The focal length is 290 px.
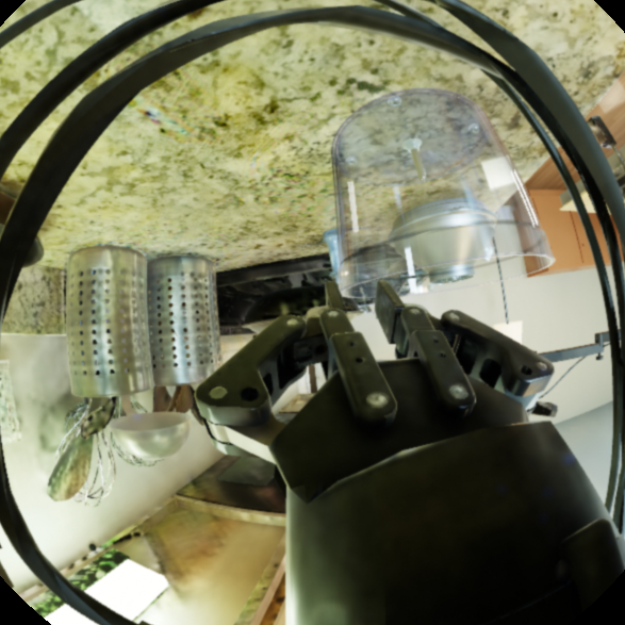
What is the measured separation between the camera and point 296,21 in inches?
0.81

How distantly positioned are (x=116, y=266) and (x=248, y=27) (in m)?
0.348

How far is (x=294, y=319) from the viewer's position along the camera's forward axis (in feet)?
0.392

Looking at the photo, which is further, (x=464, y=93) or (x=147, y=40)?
(x=464, y=93)

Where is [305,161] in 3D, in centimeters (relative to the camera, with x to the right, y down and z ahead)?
(-0.5, -11.3, 19.2)

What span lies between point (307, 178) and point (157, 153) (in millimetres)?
121

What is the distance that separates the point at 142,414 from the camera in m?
0.274

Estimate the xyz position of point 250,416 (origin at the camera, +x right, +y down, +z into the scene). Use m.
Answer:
(-0.018, 0.030, 0.078)

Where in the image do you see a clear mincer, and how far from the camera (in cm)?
(397, 154), 11.5 cm

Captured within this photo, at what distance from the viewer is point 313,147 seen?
0.576 feet

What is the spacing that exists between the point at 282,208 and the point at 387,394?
0.790ft

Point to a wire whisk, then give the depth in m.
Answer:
[104,439], 0.291 m

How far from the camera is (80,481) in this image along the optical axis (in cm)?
20.5

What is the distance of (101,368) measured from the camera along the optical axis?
25.8 cm

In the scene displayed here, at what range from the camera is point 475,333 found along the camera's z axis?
0.357 ft

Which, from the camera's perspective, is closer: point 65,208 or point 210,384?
point 210,384

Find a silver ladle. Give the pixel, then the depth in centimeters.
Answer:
(140,432), 20.3 centimeters

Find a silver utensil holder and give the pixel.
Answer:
(128, 381)

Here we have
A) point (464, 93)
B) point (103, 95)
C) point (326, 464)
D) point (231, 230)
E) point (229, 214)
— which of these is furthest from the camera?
point (231, 230)

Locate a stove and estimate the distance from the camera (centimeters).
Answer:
(281, 270), 48.7 centimeters

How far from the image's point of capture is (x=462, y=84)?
4.30 inches

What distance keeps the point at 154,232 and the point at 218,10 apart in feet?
0.852
